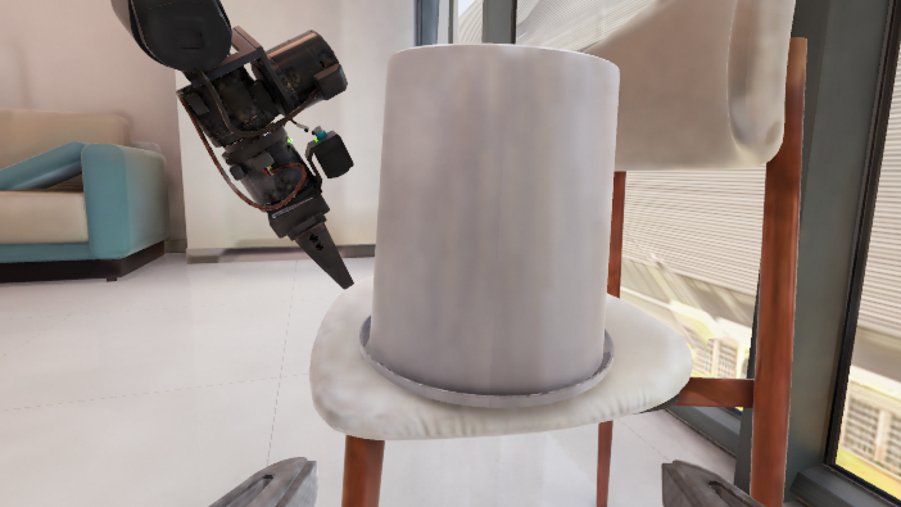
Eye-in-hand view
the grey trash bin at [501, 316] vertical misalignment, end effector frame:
Down by 1.2 centimeters.
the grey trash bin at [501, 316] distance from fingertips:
21.4 centimeters.
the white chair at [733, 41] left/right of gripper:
Right.
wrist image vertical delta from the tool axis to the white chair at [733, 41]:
Up by 17.3 centimeters.
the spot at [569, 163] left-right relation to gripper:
Right.
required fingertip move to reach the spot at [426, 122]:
Left by 3.7 centimeters / up by 11.9 centimeters / forward by 21.1 centimeters.
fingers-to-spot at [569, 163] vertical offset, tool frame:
Up by 9.1 centimeters.
